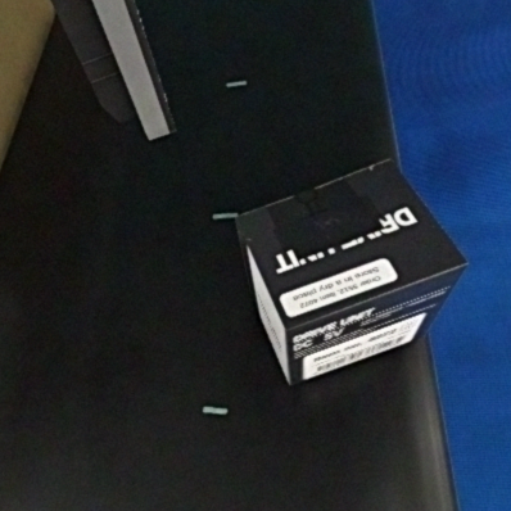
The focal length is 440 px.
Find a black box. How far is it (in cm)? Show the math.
Pixel: (348, 262)
Endpoints: (255, 304), (446, 232)
Apparent size = √((446 − 255)² + (304 − 232)²) = 204 px
True size ≈ 6.7 cm
Distance = focal length × true size ÷ apparent size = 440 × 6.7 ÷ 204 = 14.5 cm
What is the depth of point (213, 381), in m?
0.184
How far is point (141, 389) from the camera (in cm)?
18.9
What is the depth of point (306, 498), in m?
0.158
